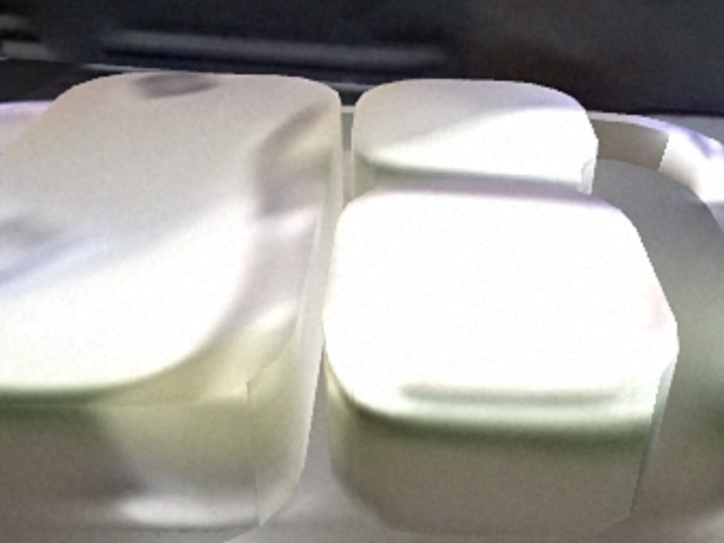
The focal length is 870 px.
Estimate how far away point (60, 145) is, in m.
0.201
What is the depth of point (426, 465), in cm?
13.8
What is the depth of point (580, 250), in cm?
16.7
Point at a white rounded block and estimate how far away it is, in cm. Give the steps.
Position in the image: (469, 348)
Endpoints: (323, 360), (676, 360)
Size in the image = 676 - 323 = 353 px
Real size ≈ 5.6 cm
Distance from the camera = focal length * real size / size in the image = 870 * 5.6 / 353 = 13.8 cm
